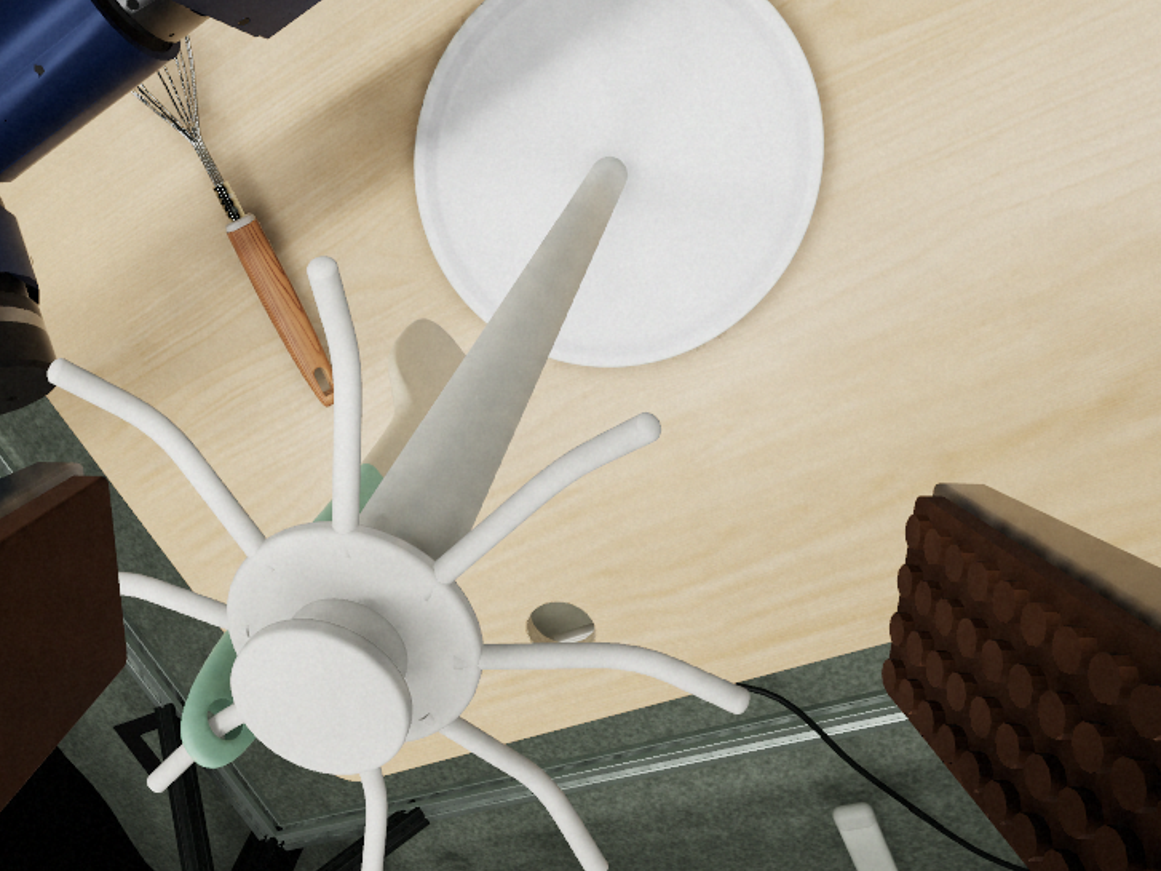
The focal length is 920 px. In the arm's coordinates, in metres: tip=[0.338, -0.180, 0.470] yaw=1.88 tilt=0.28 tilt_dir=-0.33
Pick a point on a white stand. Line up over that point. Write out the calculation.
White stand: at (586, 210)
Where the gripper would land: (651, 99)
Gap right in the image ≈ -0.017 m
Gap up in the image ≈ -0.027 m
Image right, in the arm's axes = (cos(yaw), sin(yaw)) = (cos(1.88), sin(1.88)) = (-0.304, 0.953)
Image up, in the arm's axes = (-sin(yaw), cos(yaw)) = (-0.953, -0.304)
Move = gap right * image right + gap up * image up = -0.017 * (-0.304, 0.953) + (-0.027) * (-0.953, -0.304) = (0.031, -0.008) m
Goal = tip + move = (0.338, -0.180) + (0.031, -0.008) = (0.369, -0.188) m
Length of the move = sqrt(0.031^2 + (-0.008)^2) = 0.032 m
Lined up before moving (within 0.02 m)? 0.032 >= 0.02, so no
